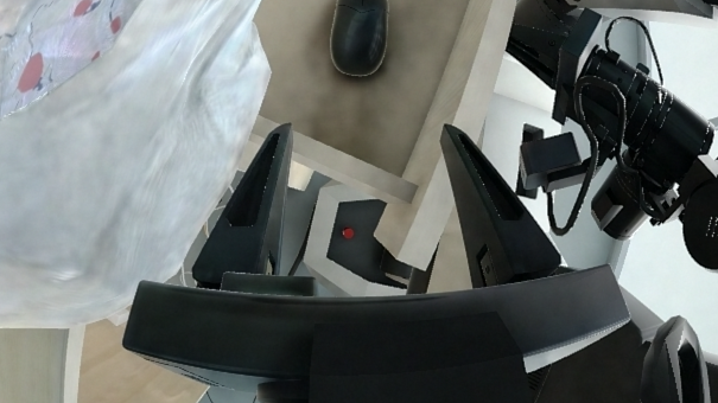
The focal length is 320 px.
1. Work out how far left or right pixel column 18, row 0 is from the claw. Report lengths in cm.
left by 29.6
2. How far are you from the black computer mouse at pixel column 354, row 7? Measure from the fingertips. Report lengths in cm. Number only.
19.4
3. In which direction and by how much should the end effector translate sideways to align with pixel column 515, row 107, in cm?
right by 20.1
4. How far is pixel column 18, row 0 in front of your fingers, counting only the gripper's forward direction, in cm? Number only.
11.0
5. How much more must the gripper move forward for its fingers to be level with pixel column 515, row 107, in cm? Number only.
20.1
6. Which way to pixel column 418, row 27 from the tool tip, left or right?
right
